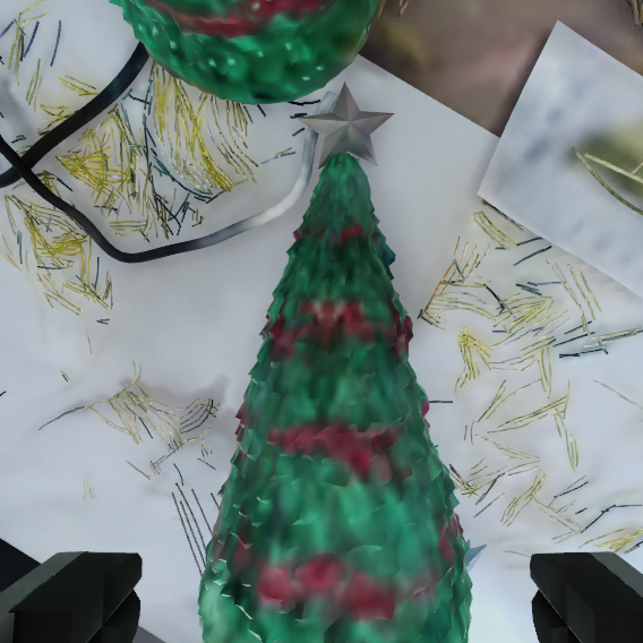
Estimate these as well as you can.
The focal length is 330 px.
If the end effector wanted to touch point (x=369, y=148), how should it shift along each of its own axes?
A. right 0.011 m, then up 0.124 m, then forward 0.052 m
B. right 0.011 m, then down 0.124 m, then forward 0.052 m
A.
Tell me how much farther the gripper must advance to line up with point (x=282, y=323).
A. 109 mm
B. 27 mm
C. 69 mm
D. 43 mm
D.
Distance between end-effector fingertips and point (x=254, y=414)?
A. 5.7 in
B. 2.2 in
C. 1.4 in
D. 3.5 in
B.
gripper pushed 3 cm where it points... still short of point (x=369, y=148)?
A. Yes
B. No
A.
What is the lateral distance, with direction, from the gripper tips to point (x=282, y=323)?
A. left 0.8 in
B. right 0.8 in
A.
